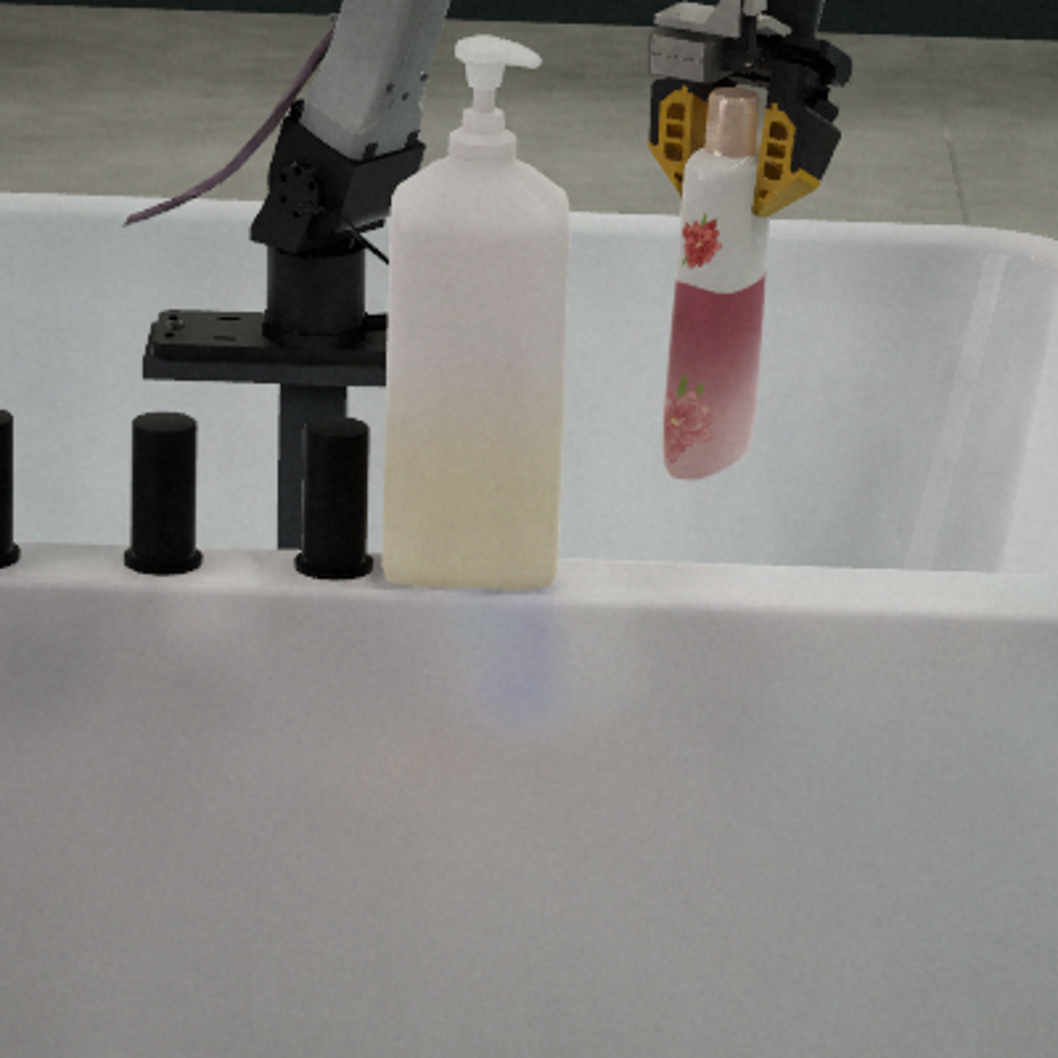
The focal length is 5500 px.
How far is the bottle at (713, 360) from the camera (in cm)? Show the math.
Actual size ≈ 18.6 cm
Endpoints: (705, 478), (728, 158)
Apparent size = √((728 - 705)² + (478 - 158)²) = 321 px
Distance from the camera = focal length · actual size / apparent size = 5500 · 18.6 / 321 = 318.7 cm
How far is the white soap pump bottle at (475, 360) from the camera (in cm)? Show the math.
Actual size ≈ 31.4 cm
Endpoints: (469, 586), (486, 34)
Apparent size = √((486 - 469)² + (586 - 34)²) = 552 px
Distance from the camera = focal length · actual size / apparent size = 5500 · 31.4 / 552 = 312.9 cm
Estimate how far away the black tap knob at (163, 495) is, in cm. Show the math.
Actual size ≈ 9.2 cm
Endpoints: (163, 412), (163, 575)
Apparent size = 575 - 412 = 163 px
Distance from the camera = focal length · actual size / apparent size = 5500 · 9.2 / 163 = 310.4 cm
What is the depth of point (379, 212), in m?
3.390
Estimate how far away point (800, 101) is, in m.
3.068
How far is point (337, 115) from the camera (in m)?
3.341
